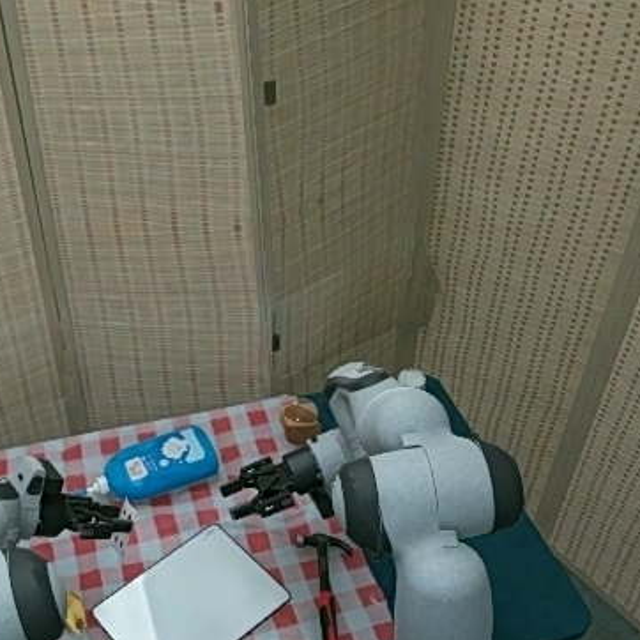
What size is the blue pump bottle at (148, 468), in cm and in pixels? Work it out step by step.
Actual size ~ 23.0 cm
Edges: (108, 483), (213, 446)
Size in pixels = sqrt((213 - 108)**2 + (483 - 446)**2) = 111 px
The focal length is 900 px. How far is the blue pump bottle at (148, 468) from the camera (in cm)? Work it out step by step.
Distance from the camera = focal length * actual size / size in pixels = 900 * 23.0 / 111 = 186.5 cm
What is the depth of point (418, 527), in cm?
100.6
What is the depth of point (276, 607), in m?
1.648
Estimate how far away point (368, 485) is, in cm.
101.6
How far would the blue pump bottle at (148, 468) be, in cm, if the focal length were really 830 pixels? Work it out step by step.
Distance from the camera = focal length * actual size / size in pixels = 830 * 23.0 / 111 = 172.0 cm
